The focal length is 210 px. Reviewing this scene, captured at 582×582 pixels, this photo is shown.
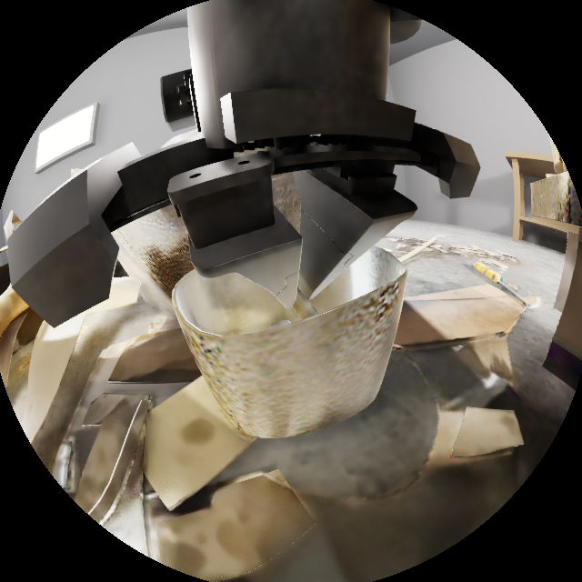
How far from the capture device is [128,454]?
6.4 cm

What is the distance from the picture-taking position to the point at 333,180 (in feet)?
0.24

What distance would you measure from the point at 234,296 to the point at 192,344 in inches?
3.36

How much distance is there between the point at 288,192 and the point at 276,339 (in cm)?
15.7

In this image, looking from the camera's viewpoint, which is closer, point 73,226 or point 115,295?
point 73,226

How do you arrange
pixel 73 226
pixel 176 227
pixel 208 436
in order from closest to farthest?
pixel 73 226 → pixel 208 436 → pixel 176 227

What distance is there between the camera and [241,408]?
77 mm

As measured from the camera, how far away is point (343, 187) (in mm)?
70

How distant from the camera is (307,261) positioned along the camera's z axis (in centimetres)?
10.6

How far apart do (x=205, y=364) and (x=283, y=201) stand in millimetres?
159

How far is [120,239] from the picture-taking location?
0.463ft

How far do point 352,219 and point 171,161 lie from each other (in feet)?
0.20

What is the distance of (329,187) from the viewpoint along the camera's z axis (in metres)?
0.07

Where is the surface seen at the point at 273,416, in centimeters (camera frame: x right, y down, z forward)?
(-0.8, 5.3, 7.8)

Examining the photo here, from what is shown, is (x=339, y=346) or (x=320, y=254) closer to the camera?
(x=339, y=346)

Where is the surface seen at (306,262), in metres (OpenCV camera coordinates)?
(0.008, -0.015, 0.108)

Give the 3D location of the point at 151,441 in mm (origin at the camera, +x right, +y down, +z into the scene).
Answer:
(-84, 91, 82)

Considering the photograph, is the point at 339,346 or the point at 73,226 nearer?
the point at 73,226

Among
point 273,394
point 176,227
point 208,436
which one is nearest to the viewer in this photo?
point 273,394

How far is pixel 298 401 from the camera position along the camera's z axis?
76 mm

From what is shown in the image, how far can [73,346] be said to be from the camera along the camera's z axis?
104 mm

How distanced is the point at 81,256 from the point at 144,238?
15.4 centimetres
